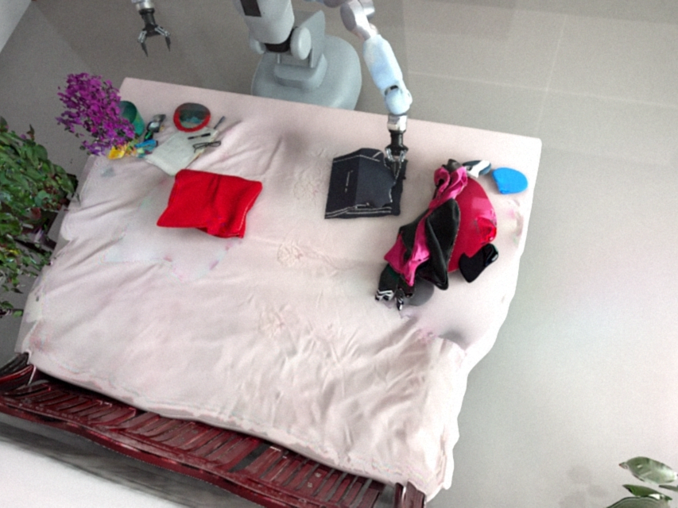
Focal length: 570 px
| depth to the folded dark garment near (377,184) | 2.3 metres |
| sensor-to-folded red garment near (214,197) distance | 2.4 metres |
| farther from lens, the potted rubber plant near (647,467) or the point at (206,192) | the point at (206,192) |
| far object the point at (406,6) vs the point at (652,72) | the point at (406,6) |
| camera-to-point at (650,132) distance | 2.8 metres |
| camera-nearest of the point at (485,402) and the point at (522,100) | the point at (485,402) |
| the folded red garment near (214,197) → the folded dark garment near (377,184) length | 0.7 metres |
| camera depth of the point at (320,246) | 2.3 metres |
